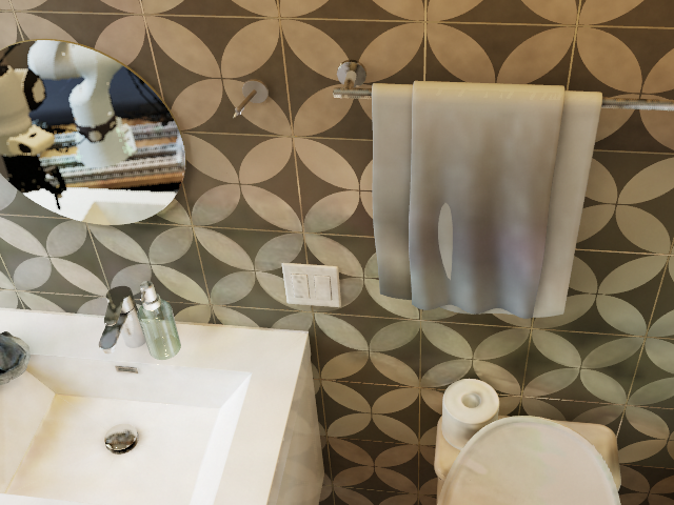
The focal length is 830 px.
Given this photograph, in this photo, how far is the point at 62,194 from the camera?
161.0 cm

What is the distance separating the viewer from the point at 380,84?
127.7cm

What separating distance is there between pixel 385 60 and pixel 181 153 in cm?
42.1

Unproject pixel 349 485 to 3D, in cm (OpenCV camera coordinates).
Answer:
(3.2, 61.4, 218.2)

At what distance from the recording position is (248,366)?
68.11 inches

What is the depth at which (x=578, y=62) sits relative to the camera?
126.5 cm

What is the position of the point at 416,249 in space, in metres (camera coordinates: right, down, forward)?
(0.140, -0.005, 1.462)

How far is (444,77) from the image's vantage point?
1.319 metres

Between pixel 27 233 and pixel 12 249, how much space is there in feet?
0.241

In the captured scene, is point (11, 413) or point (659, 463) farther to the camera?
point (659, 463)

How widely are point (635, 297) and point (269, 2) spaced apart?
87.4 centimetres

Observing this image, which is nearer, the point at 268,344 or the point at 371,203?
the point at 371,203

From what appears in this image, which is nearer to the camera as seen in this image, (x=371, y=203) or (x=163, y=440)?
(x=371, y=203)

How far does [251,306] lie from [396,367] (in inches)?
13.70

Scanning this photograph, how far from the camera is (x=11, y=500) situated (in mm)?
1530

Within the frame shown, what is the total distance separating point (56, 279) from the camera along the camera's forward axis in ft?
5.908

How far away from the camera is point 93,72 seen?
4.635 ft
